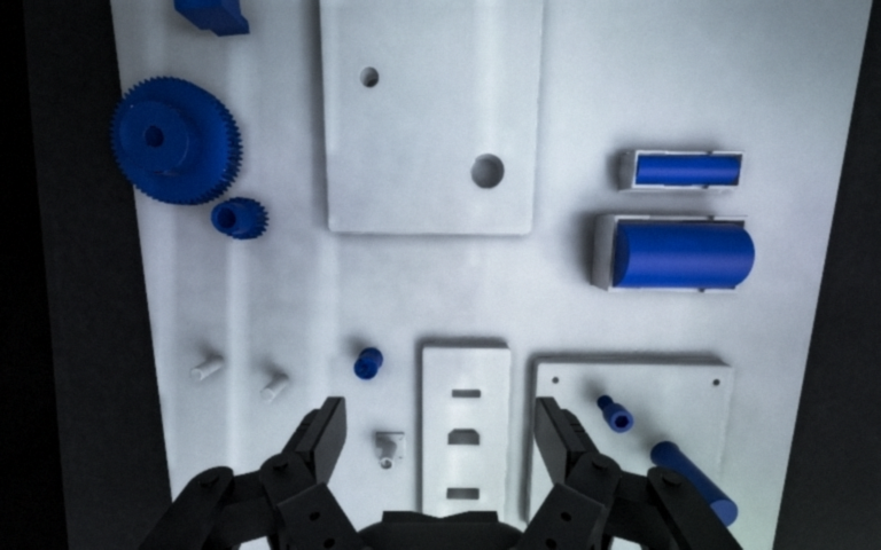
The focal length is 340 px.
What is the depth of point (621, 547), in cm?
21.7
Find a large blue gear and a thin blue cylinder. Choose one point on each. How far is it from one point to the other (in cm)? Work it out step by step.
Large blue gear: pixel (169, 141), depth ≈ 16.3 cm
Thin blue cylinder: pixel (711, 169), depth ≈ 16.8 cm
Difference across the image ≈ 26.5 cm
Depth difference = 16.8 - 16.3 = 0.5 cm
Distance = sqrt(difference across the image^2 + depth difference^2) = sqrt(26.5^2 + 0.5^2) = 26.5 cm
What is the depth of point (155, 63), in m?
0.177
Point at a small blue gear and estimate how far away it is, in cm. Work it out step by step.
Pixel: (227, 213)
Edge pixels: (240, 197), (240, 239)
Apparent span = 239 - 197 = 42 px
Physical span ≈ 2.2 cm
Distance from the camera = focal length * physical span / apparent span = 340 * 2.2 / 42 = 17.8 cm
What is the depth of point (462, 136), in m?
0.168
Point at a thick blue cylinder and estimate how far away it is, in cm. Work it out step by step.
Pixel: (642, 253)
Edge pixels: (683, 287), (684, 223)
Apparent span = sqrt((684 - 683)^2 + (287 - 223)^2) = 64 px
Physical span ≈ 3.1 cm
Distance from the camera = focal length * physical span / apparent span = 340 * 3.1 / 64 = 16.5 cm
